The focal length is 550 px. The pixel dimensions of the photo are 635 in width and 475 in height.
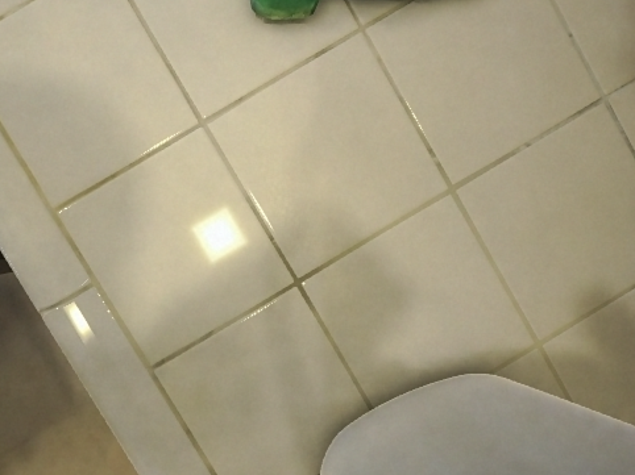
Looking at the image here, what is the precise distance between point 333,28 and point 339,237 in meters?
0.13

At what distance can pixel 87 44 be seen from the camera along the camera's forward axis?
314mm

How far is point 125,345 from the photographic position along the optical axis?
31.9cm

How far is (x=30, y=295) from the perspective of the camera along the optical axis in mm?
309

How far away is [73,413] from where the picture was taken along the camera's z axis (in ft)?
3.85

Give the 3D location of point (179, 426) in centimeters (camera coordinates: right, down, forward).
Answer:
(-8.5, 11.6, 32.4)

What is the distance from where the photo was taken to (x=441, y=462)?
0.762 ft

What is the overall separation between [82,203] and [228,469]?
18.5 centimetres

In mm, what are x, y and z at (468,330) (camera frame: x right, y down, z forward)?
(92, 59, 354)

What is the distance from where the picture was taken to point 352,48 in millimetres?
341

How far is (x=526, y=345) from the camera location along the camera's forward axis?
36.1 centimetres

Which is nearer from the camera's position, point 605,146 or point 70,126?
point 70,126

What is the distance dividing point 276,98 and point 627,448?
0.24m

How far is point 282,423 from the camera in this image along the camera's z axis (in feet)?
1.10

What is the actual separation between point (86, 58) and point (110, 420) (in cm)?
21.7

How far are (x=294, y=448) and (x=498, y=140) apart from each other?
22.8cm

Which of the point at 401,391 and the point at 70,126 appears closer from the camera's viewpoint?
the point at 70,126

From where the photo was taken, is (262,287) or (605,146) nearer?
(262,287)

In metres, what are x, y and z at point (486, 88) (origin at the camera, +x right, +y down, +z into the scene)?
(0.102, -0.091, 0.355)

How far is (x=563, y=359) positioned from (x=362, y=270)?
140 mm

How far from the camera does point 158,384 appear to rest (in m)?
0.32
